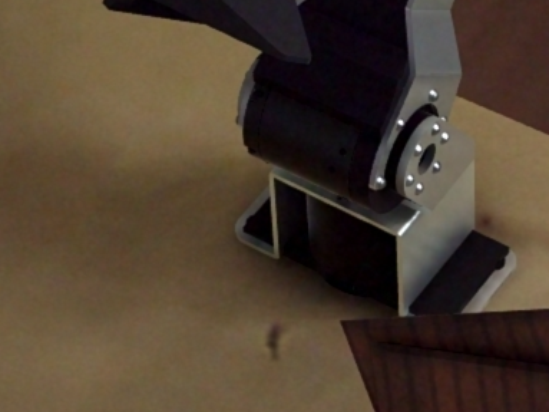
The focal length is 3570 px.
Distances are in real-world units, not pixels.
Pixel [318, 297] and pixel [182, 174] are 0.10 metres apart.
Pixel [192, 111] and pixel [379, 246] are 0.14 metres apart.
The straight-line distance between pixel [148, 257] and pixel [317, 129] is 0.15 metres.
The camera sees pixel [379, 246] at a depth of 1.52 metres.
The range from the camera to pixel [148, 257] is 1.56 metres.
